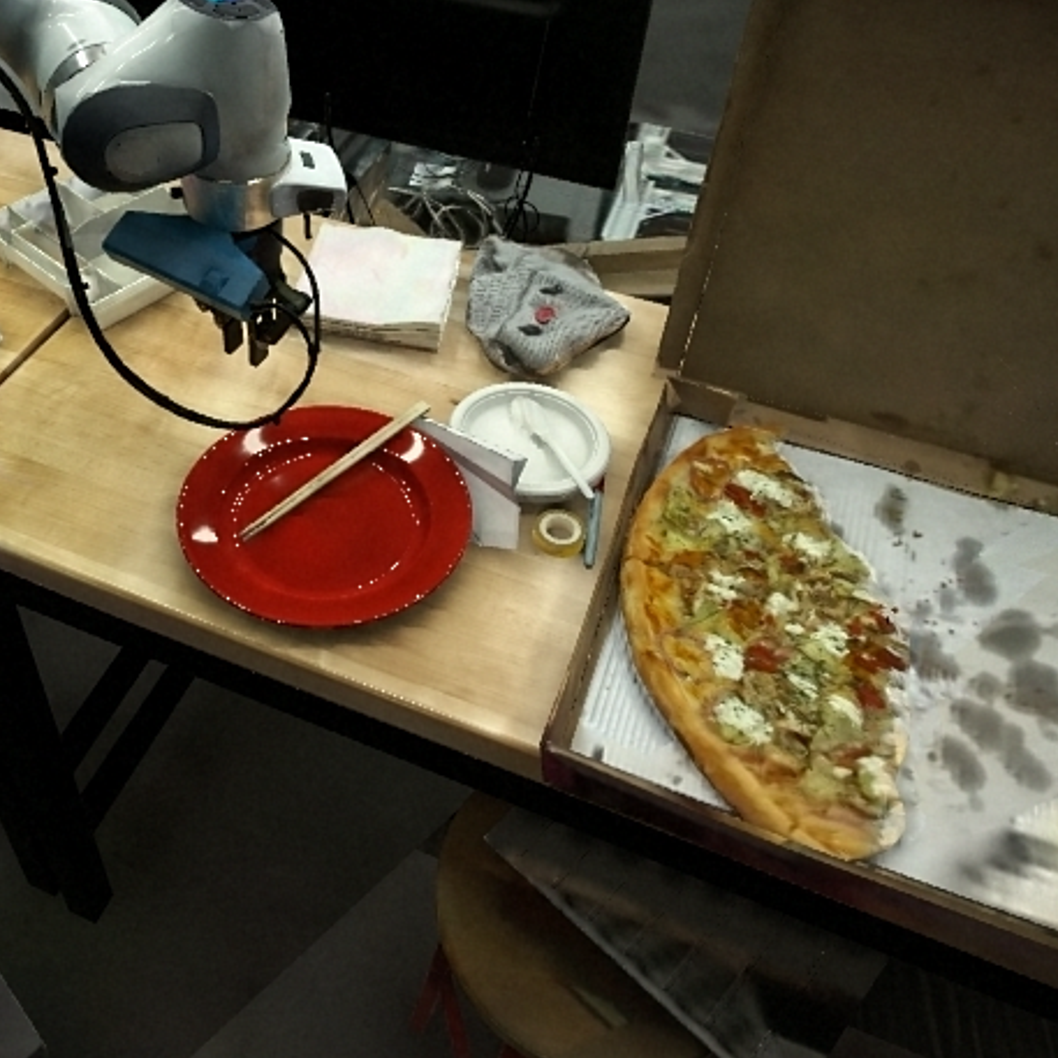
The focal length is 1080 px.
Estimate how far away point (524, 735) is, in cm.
82.0
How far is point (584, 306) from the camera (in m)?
1.165
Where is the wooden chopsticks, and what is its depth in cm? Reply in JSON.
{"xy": [406, 422], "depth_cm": 102.4}
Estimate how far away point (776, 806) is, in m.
0.757
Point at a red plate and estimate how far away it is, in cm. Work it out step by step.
Pixel: (332, 547)
Opposite edges: (176, 517), (472, 517)
Apparent size = 472 - 176 = 296 px
Actual size ≈ 25.8 cm
Depth = focal length · actual size / apparent size = 1080 · 25.8 / 296 = 94.1 cm
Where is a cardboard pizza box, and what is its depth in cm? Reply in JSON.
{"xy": [915, 98], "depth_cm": 90.6}
